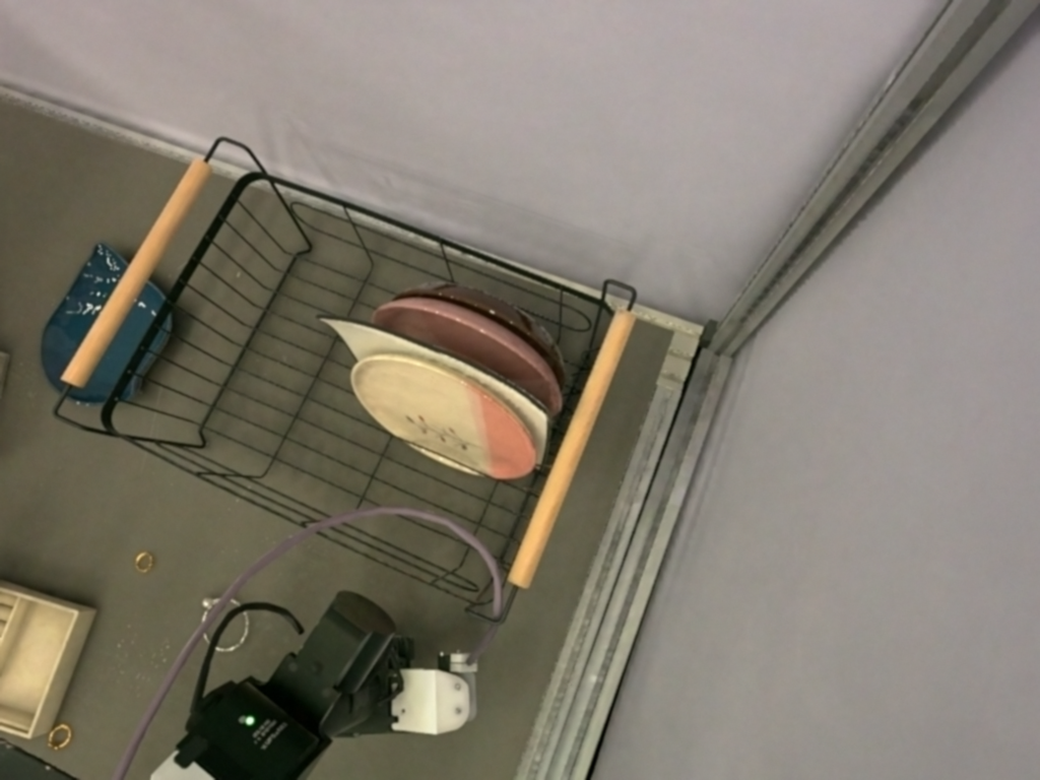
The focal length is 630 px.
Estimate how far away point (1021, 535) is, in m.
0.192
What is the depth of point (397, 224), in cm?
65.4
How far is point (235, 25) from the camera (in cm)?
58.7
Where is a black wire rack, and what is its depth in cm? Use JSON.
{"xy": [537, 523], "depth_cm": 52.1}
